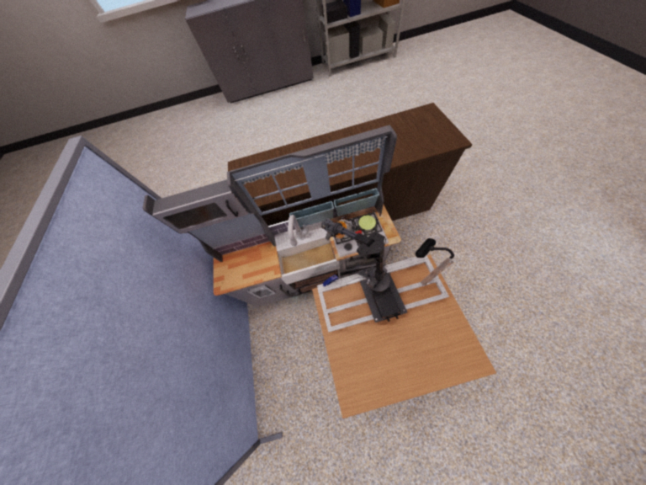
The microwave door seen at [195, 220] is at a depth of 88.0 cm.
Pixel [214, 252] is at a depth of 117.2 cm.
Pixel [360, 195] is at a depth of 113.8 cm.
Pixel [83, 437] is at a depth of 50.2 cm.
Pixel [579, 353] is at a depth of 124.3 cm.
